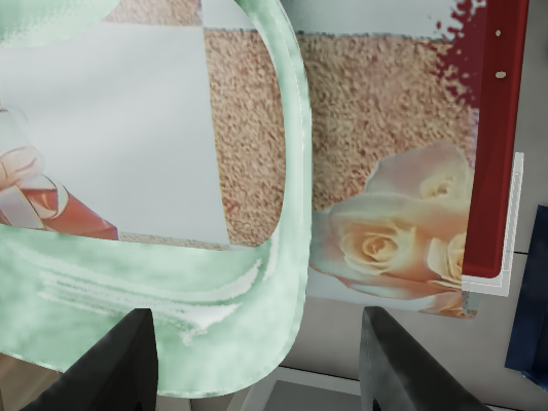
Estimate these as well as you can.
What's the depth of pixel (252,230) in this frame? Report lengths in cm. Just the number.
19.7
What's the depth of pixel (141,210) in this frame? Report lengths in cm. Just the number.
20.5
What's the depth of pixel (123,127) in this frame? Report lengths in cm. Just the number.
19.2
